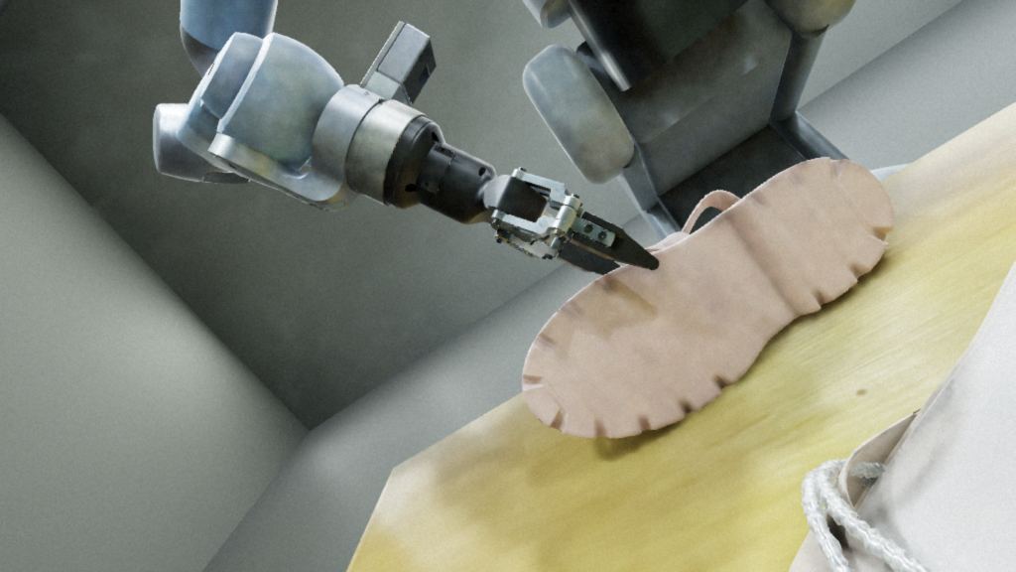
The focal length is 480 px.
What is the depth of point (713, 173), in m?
0.602
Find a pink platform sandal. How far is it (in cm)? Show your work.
Pixel: (754, 285)
Edge pixels: (543, 423), (873, 174)
Apparent span = sqrt((873 - 543)^2 + (423 - 174)^2) = 413 px
Real span ≈ 28.5 cm
Distance = focal length * real span / apparent span = 480 * 28.5 / 413 = 33.1 cm
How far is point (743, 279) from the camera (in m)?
0.348
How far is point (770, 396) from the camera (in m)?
0.307
